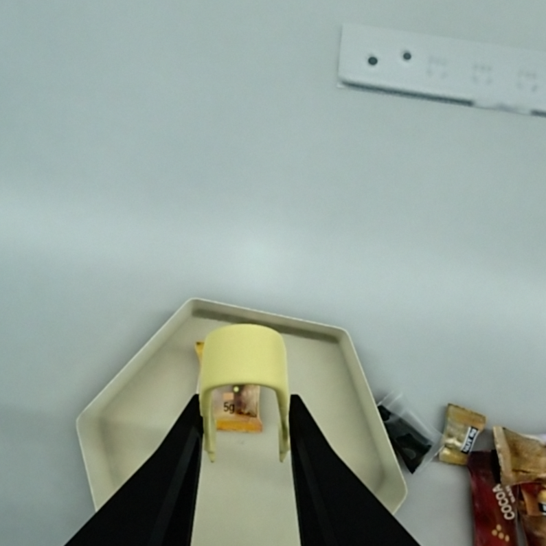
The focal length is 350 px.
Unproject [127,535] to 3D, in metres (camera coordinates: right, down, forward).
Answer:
(-0.030, 0.053, 0.066)

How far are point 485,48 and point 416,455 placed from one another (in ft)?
1.260

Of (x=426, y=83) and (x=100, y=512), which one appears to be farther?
(x=426, y=83)

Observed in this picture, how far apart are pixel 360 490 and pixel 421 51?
406 millimetres

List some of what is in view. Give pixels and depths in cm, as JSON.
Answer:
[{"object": "black wrapped candy", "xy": [408, 437], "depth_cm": 25.7}, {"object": "gold wrapped candy", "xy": [456, 448], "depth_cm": 26.2}]

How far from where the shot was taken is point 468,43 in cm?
36.8

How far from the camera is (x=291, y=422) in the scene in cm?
12.5

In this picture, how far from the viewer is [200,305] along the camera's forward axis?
0.268 metres

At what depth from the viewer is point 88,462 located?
22.2cm

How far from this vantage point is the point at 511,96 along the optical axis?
1.167 feet

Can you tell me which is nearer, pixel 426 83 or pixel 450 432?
pixel 450 432

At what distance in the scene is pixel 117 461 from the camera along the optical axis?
0.811 feet

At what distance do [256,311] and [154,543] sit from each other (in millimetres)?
188

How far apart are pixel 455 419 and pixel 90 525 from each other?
27.2 centimetres

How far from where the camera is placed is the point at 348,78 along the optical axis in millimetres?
349

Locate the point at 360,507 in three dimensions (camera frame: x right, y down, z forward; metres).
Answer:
(0.019, 0.053, 0.077)

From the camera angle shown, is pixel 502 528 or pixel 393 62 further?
pixel 393 62

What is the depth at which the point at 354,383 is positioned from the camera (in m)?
0.269
